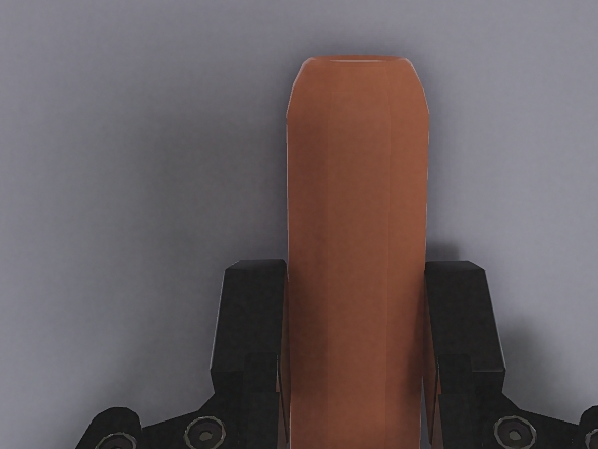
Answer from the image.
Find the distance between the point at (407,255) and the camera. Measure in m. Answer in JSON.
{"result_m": 0.11}
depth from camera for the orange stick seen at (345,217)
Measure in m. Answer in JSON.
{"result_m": 0.11}
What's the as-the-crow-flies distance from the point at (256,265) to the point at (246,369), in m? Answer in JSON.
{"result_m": 0.02}
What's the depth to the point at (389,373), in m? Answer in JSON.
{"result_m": 0.12}
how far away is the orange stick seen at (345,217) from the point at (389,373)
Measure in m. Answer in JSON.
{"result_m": 0.02}
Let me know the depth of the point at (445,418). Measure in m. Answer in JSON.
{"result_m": 0.10}
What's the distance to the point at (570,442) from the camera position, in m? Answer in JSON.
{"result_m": 0.10}
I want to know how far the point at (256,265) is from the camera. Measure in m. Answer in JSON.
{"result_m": 0.12}
